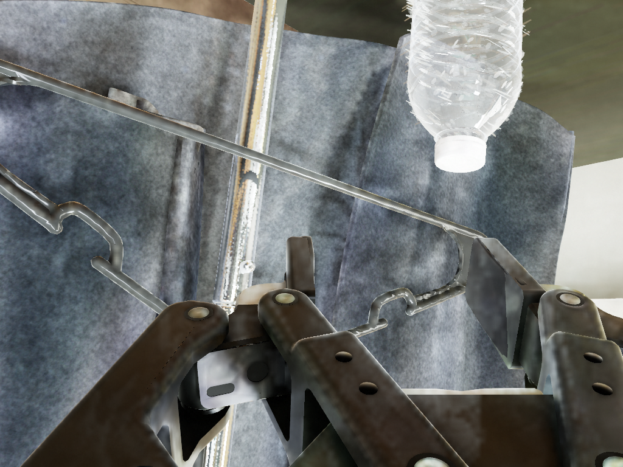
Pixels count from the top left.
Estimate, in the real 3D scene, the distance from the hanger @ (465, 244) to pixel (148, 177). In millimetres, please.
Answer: Around 249 mm
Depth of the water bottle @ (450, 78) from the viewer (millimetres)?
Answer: Around 300 mm
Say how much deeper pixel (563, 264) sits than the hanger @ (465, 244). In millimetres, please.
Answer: Around 526 mm
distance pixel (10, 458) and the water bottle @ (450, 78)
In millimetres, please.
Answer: Around 311 mm
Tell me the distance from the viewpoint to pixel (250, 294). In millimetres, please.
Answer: Around 134 mm
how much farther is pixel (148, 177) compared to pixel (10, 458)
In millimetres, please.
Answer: Around 67 mm
